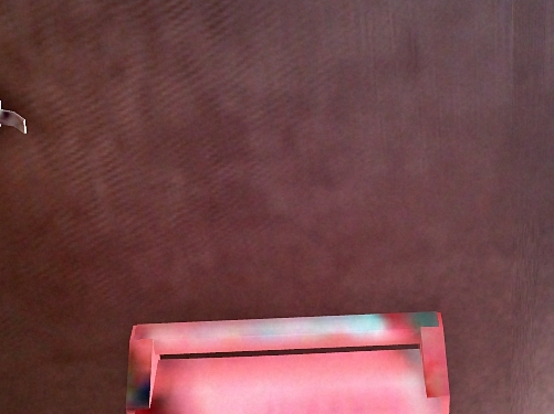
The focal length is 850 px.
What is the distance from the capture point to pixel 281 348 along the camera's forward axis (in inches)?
3.48

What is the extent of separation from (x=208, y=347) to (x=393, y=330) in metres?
0.019

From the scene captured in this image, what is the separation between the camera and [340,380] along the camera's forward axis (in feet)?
0.284

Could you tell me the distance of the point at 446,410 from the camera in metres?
0.085

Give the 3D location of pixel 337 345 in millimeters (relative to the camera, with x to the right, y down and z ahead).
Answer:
(6, 14, 88)

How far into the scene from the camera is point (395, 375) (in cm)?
8.7

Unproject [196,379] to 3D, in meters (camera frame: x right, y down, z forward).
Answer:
(-0.008, 0.018, 0.088)

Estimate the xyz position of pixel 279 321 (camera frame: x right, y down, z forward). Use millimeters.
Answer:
(0, 12, 88)

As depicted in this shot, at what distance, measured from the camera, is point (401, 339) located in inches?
3.42

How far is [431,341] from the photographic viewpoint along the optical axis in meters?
0.086

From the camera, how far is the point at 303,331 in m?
0.087

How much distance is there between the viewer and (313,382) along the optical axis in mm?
87

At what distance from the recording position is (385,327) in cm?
8.7

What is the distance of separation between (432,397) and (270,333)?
0.058ft

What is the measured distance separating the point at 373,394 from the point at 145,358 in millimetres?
24

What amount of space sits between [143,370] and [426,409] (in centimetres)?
2.9
